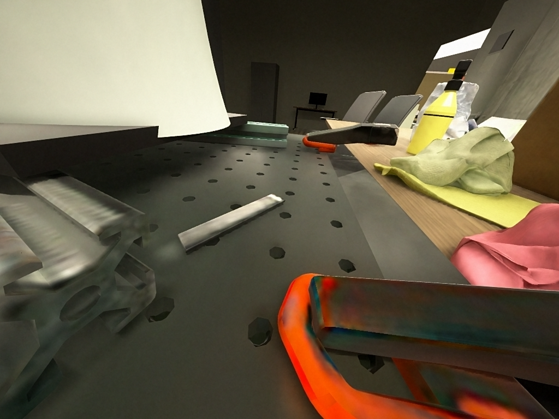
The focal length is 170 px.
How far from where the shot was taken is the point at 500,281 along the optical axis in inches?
4.55

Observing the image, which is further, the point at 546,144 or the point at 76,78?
the point at 546,144

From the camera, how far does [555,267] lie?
0.359ft

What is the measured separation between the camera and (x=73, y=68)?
0.200ft

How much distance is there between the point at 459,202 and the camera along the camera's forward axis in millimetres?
259

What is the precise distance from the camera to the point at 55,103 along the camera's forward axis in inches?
2.41

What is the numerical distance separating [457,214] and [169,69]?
1.128 ft

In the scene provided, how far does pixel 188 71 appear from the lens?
87 millimetres

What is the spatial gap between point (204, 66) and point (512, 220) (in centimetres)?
38.2

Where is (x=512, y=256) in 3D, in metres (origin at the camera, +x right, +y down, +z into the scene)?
(0.170, 0.034, 0.124)

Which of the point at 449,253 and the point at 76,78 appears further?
the point at 449,253

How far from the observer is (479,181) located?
30.0cm

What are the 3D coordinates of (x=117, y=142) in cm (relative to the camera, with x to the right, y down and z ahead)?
(-6.1, -2.5, 6.4)

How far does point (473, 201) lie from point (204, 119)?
1.277 feet

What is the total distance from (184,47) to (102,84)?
1.66 inches

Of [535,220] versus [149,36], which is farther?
[535,220]

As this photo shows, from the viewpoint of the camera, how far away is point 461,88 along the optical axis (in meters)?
0.63
